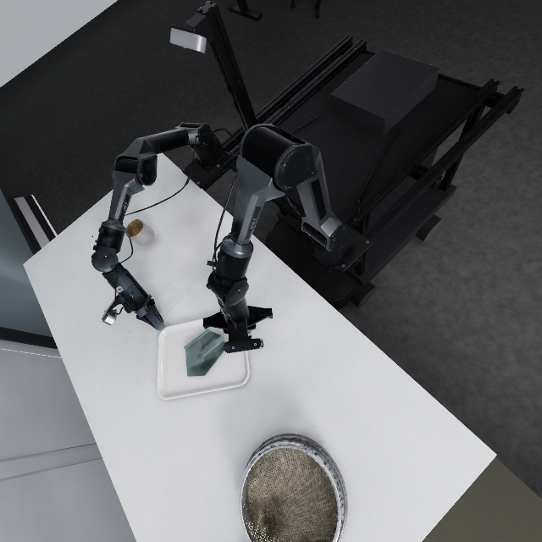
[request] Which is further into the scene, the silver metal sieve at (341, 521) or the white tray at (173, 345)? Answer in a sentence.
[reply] That's the white tray.
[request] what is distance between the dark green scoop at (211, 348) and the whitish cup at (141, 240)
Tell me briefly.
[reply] Roughly 17.4 inches in a straight line.
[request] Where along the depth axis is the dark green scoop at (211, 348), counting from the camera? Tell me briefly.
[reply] About 30.1 inches from the camera.
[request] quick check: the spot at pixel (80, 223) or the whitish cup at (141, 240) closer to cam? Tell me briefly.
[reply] The whitish cup at (141, 240), by the look of it.
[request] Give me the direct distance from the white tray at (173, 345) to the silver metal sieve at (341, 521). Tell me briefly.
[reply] Somewhere around 21.8 inches.
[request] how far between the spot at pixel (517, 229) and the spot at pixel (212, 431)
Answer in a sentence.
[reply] My estimate is 65.4 inches.
